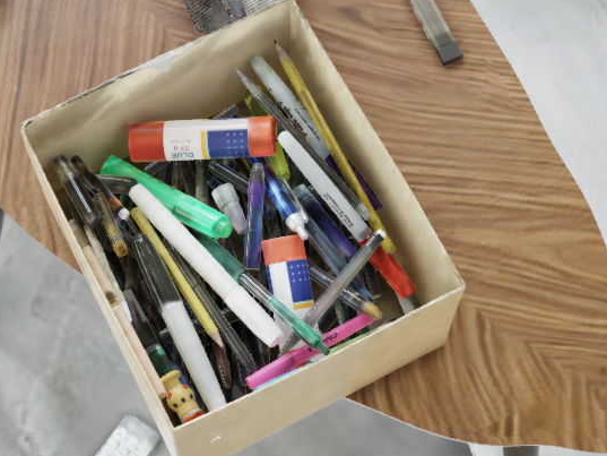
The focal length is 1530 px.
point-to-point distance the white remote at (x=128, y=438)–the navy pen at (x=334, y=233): 54 cm.
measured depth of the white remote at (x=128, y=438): 148 cm.
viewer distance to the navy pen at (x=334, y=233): 101 cm.
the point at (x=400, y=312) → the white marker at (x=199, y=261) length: 15 cm.
